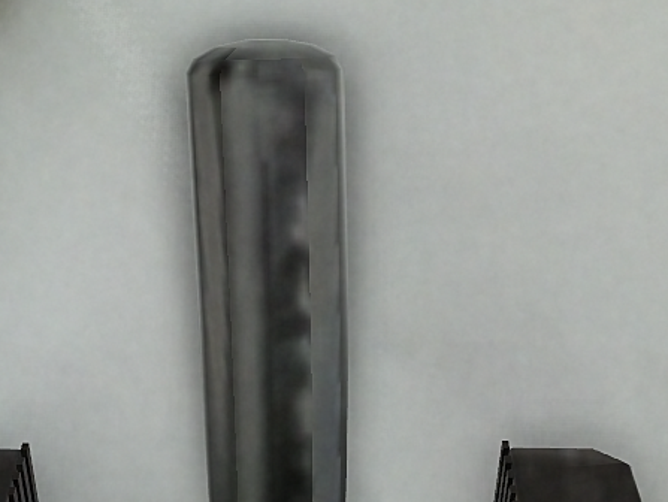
Operator: Range to the black pen at (278, 103)?
(A) 52 mm
(B) 96 mm
Robot: (B)
Operator: What is the depth value of the spot at (469, 404)?
(A) 54 mm
(B) 28 mm
(C) 106 mm
Robot: (C)
Operator: Quick check: how far is the spot at (469, 404) from the black pen at (278, 103)?
(A) 17 mm
(B) 5 mm
(C) 9 mm
(D) 32 mm
Robot: (D)
Operator: Give me the range from the camera to the spot at (253, 142).
(A) 208 mm
(B) 96 mm
(C) 449 mm
(D) 45 mm
Robot: (B)
Operator: Could you tell me how far apart the spot at (189, 100) and the spot at (171, 326) really are?
Robot: 20 mm
